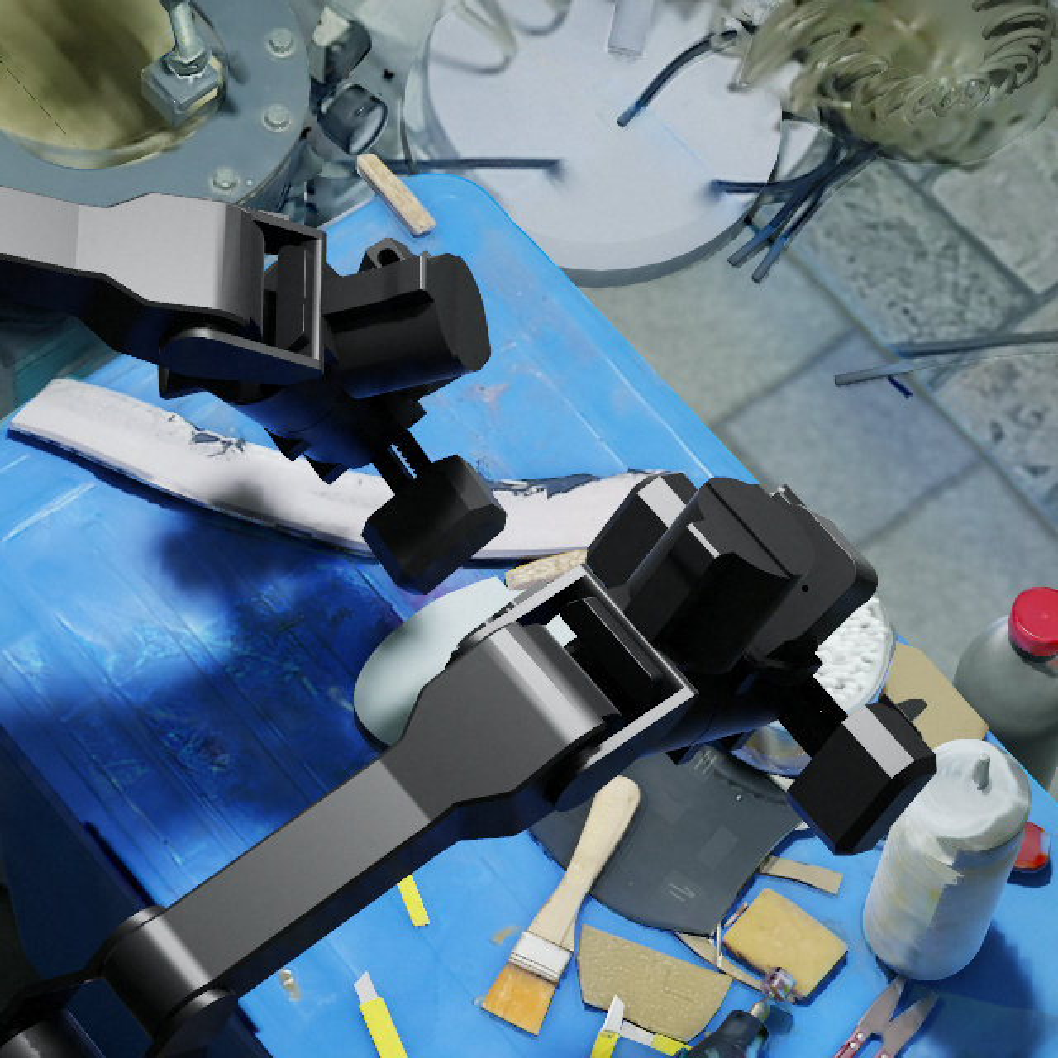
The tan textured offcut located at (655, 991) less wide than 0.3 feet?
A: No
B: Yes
B
